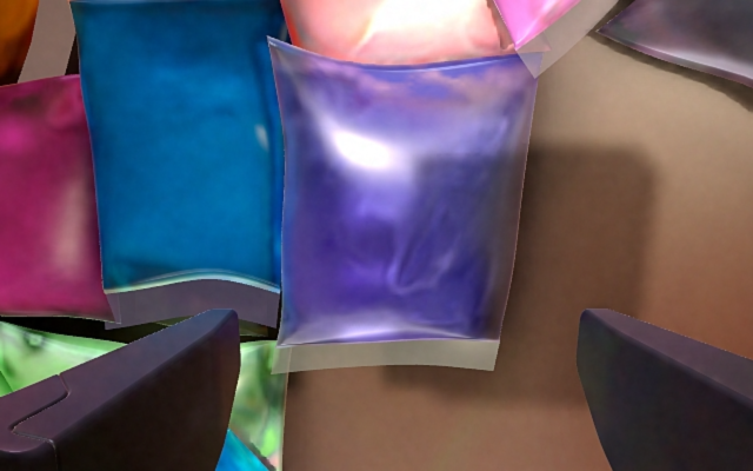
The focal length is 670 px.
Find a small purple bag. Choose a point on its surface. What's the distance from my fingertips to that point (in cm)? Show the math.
Where the fingertips would meet: pixel (408, 342), depth ≈ 10.9 cm
Small purple bag: pixel (454, 148), depth ≈ 13.9 cm
Forward = object depth − fingertip depth = 13.9 − 10.9 = 3.0 cm
Right of the fingertips ≈ 1.1 cm
Down from the fingertips ≈ -3.5 cm
Straight-line distance = √(forward² + right² + down²) = √(3.0² + 1.1² + (-3.5)²) = 4.7 cm
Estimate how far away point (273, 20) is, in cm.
14.6
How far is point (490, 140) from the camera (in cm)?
14.1
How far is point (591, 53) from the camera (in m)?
0.148
